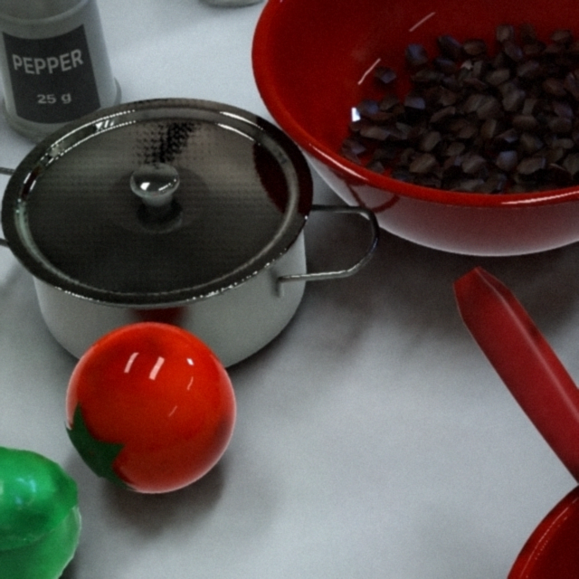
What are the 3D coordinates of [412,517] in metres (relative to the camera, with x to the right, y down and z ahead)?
(0.037, 0.067, 0.527)

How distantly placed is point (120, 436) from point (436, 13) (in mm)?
234

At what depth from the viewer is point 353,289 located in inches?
23.43

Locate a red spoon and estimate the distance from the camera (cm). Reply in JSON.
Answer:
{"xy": [526, 376], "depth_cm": 45.3}

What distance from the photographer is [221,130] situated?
0.598 metres

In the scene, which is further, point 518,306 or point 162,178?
point 162,178

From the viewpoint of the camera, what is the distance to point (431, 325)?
0.581m

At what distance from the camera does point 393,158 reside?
626 mm

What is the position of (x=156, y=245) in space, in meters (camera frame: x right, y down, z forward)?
(-0.042, -0.014, 0.557)

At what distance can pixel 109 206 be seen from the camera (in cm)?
57.1

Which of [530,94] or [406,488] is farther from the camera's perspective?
[530,94]

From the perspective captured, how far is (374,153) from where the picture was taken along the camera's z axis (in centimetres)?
62.6

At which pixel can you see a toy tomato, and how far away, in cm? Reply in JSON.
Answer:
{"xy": [150, 426], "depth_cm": 50.4}

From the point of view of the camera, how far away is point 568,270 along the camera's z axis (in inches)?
23.43

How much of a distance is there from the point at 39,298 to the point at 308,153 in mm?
102

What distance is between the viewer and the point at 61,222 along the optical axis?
568 millimetres

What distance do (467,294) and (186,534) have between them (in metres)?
0.126

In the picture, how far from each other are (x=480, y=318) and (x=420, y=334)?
0.408 feet

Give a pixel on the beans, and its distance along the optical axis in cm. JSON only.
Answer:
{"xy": [449, 107], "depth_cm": 63.4}

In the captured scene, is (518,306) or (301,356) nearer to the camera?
(518,306)
